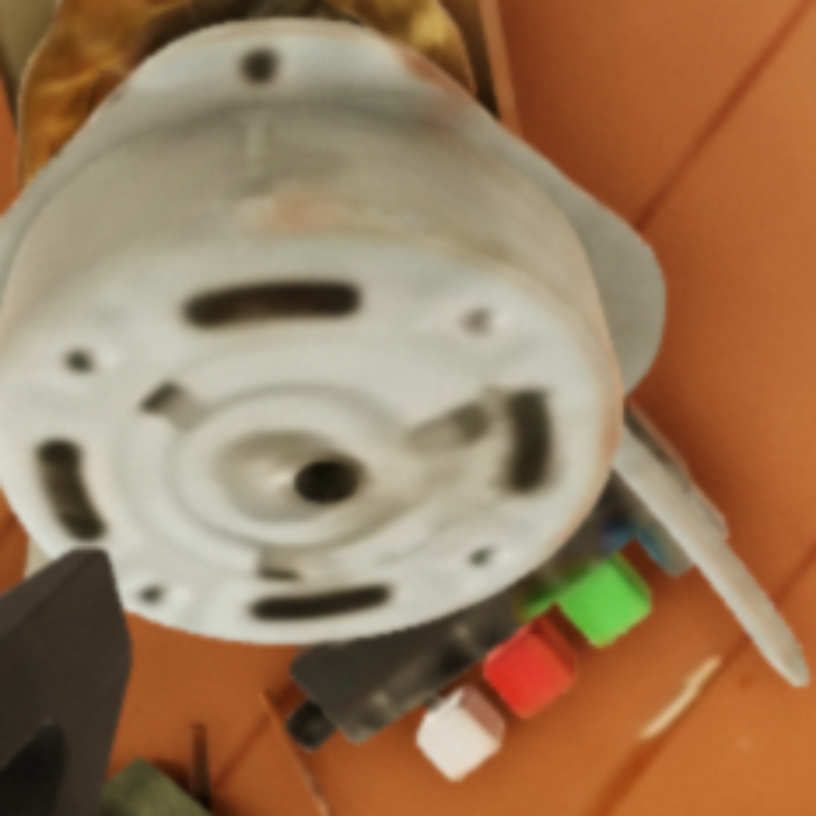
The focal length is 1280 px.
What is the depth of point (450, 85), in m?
0.165
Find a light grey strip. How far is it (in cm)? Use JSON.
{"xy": [681, 506], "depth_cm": 21.5}
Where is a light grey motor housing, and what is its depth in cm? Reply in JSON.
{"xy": [229, 264], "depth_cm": 14.6}
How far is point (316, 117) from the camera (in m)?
0.160
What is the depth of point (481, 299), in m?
0.156
